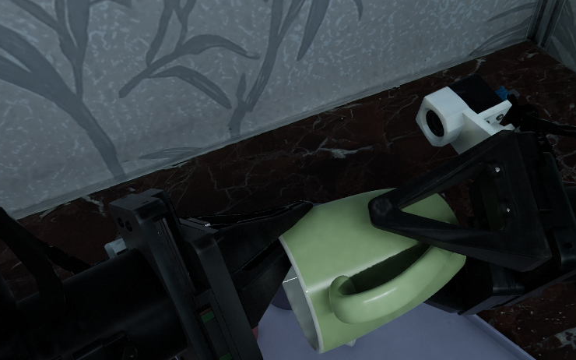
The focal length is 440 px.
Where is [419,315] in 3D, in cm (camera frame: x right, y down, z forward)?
(14.9, 15.4, 50.2)

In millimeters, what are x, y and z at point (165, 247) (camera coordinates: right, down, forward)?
(-55, 30, 198)

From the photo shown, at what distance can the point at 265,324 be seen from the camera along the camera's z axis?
51.6 centimetres

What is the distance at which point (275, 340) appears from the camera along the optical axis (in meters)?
0.50

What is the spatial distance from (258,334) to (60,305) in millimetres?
359

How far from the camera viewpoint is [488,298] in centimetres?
26.2

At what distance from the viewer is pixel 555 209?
0.22m

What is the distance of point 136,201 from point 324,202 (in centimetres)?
43.6

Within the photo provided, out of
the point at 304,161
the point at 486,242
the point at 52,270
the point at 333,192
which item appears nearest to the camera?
the point at 52,270

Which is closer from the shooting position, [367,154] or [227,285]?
[227,285]

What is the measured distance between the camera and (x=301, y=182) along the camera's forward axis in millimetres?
654

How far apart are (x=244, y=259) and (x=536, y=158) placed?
0.15 meters

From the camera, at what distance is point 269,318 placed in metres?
0.52

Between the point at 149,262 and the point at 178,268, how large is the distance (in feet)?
0.05

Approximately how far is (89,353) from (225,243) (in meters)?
0.07

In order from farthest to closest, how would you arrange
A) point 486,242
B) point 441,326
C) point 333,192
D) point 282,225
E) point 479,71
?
1. point 479,71
2. point 333,192
3. point 441,326
4. point 282,225
5. point 486,242

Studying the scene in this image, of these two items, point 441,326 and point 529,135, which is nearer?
point 529,135

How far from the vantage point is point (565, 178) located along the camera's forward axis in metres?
0.61

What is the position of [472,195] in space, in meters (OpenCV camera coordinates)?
(0.116, 0.010, 0.279)

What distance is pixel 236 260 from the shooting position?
210 millimetres

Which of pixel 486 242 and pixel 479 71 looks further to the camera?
pixel 479 71

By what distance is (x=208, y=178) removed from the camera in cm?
68.2

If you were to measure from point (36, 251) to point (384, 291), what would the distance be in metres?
0.14
